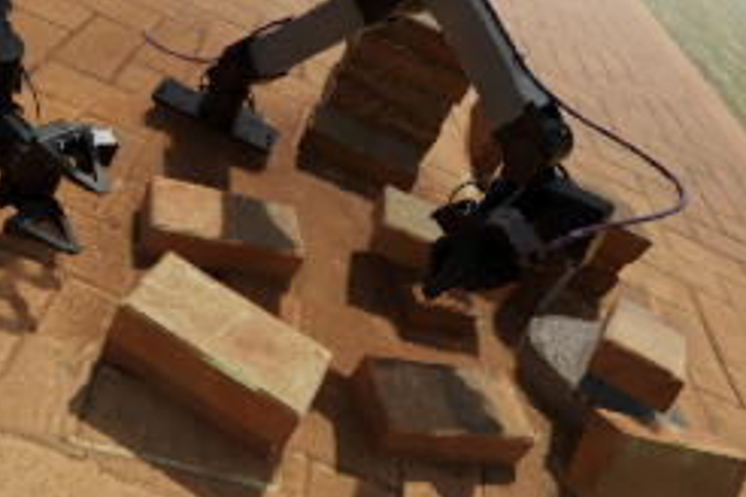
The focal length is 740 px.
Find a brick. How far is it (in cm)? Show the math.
Pixel: (686, 468)
Edges: (576, 453), (742, 490)
Span in the image = sqrt((742 - 576)^2 + (490 - 453)^2) = 170 px
Real span: about 20.5 cm
Depth = focal length * real span / span in the image = 740 * 20.5 / 170 = 89.2 cm
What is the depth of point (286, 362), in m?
0.704
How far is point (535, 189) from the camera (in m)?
0.837
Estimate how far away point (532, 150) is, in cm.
79.0
